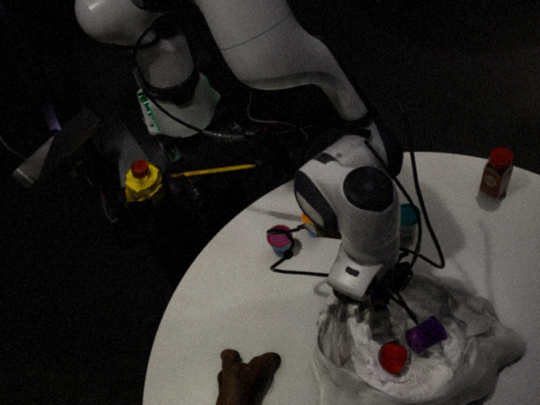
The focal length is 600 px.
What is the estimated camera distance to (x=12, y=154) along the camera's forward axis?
2540mm

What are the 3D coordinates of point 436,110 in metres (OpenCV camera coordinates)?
(0.656, -0.365, 2.359)

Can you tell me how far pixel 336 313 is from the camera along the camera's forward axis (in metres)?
1.082

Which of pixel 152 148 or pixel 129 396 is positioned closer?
pixel 152 148

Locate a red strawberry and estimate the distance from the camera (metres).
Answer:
[389, 363], 1.019 metres

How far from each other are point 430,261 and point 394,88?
162.8 centimetres

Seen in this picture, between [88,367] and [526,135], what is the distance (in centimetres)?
174.9

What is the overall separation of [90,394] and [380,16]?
2.002 m

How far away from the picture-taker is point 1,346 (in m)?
2.007

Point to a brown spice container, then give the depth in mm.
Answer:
(489,187), 1207 mm

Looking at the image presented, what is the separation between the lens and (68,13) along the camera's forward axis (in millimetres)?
1654

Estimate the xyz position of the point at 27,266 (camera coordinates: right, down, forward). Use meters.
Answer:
(-0.889, 0.233, 2.188)

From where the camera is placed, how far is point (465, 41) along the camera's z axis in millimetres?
2566

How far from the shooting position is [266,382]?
1.056 m

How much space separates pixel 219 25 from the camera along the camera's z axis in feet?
2.524

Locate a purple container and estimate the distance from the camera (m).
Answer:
(432, 334), 1.026 m

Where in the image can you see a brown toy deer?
[246,393]

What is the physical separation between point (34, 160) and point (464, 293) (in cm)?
75.9

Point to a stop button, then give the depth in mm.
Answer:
[138,185], 1248 mm

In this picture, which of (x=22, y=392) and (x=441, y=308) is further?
(x=22, y=392)

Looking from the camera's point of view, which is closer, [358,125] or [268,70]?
[268,70]

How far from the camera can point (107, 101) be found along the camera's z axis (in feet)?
5.051

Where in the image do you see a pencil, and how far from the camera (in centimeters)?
(247, 165), 131.6 centimeters
